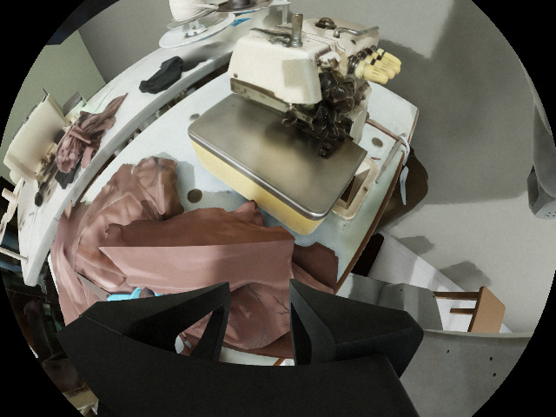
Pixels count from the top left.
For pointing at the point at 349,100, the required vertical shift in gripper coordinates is up.
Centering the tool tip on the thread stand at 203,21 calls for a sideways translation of 10.8 cm to the left.
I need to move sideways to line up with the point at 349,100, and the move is 9.2 cm to the right.
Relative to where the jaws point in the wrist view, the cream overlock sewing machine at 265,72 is 17.0 cm up.
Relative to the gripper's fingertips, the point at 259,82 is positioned 0.9 cm to the left, 16.5 cm up and 10.1 cm forward.
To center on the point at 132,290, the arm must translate left.
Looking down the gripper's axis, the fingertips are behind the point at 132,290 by 8.3 cm.
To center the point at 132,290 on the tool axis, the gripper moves 18.4 cm to the left and 7.7 cm down.
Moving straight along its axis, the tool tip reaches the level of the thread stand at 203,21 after 14.1 cm.
